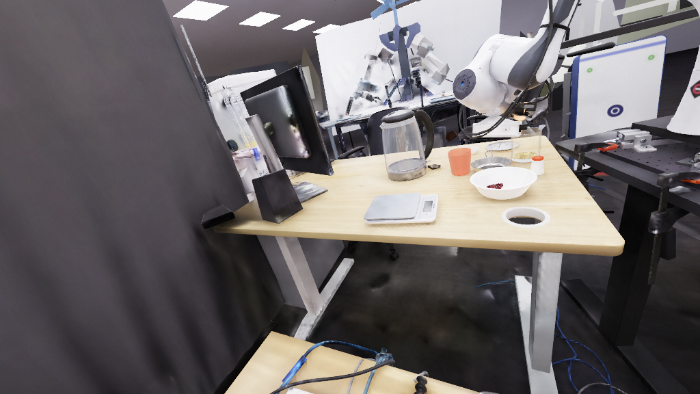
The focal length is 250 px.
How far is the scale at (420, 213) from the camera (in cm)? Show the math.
Real span ≈ 19.9 cm
Opposite edges: (367, 209), (437, 207)
Span in the image = √((437 − 367)² + (209 − 207)²) = 70 px
Depth = focal length × real span ÷ span in the image = 250 × 19.9 ÷ 70 = 71.1 cm
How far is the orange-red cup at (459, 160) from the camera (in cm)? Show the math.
Real span ≈ 10.8 cm
Opposite edges: (459, 147), (459, 176)
Span in the image = 176 − 147 = 29 px
Depth = focal length × real span ÷ span in the image = 250 × 10.8 ÷ 29 = 93.1 cm
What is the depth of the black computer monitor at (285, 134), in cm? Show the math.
Real span ≈ 36.5 cm
Opposite edges: (269, 79), (297, 170)
Span in the image = √((297 − 269)² + (170 − 79)²) = 95 px
Depth = focal length × real span ÷ span in the image = 250 × 36.5 ÷ 95 = 96.1 cm
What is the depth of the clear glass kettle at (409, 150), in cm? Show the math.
Real span ≈ 25.5 cm
Opposite edges: (404, 110), (413, 179)
Span in the image = √((413 − 404)² + (179 − 110)²) = 70 px
Depth = focal length × real span ÷ span in the image = 250 × 25.5 ÷ 70 = 91.1 cm
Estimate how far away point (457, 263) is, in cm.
153.3
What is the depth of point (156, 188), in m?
0.95
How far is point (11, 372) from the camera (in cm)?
65.5
